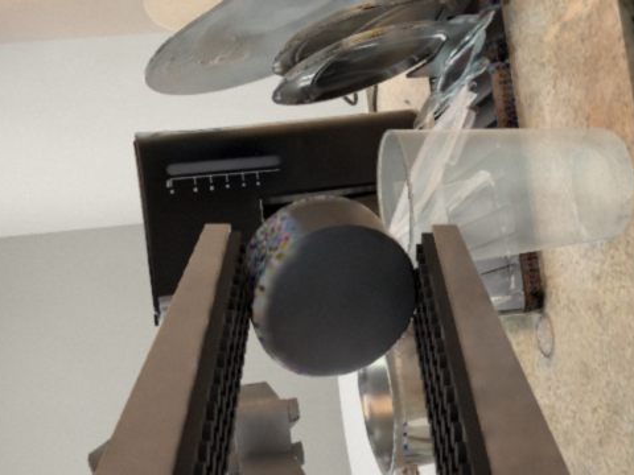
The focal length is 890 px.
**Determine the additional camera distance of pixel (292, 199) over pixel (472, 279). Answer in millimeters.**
I'd say 837 mm.

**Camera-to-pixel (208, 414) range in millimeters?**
Its depth is about 114 mm.

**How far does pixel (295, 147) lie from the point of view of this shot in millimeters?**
947 mm, roughly.

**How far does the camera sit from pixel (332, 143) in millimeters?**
Around 954 mm.

